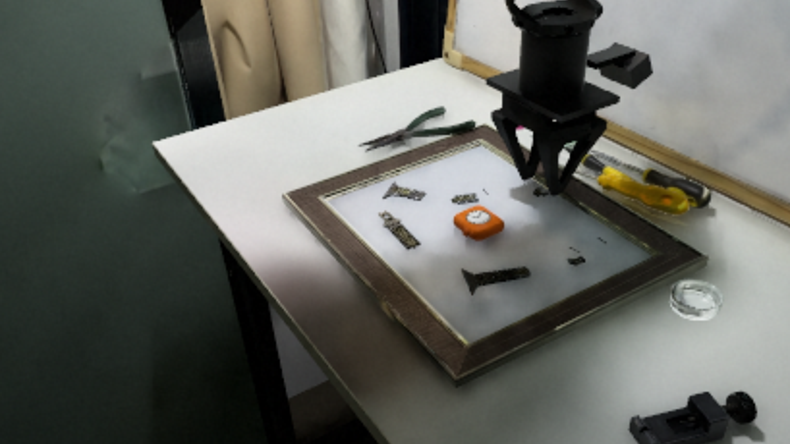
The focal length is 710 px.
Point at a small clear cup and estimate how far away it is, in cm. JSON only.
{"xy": [682, 292], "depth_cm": 56.9}
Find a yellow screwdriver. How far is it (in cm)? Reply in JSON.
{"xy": [678, 201], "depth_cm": 64.3}
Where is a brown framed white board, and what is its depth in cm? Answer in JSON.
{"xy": [557, 309], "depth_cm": 55.3}
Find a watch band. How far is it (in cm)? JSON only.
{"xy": [516, 275], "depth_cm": 59.3}
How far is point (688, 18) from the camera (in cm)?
66.1
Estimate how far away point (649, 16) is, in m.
0.696
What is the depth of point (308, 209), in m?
0.692
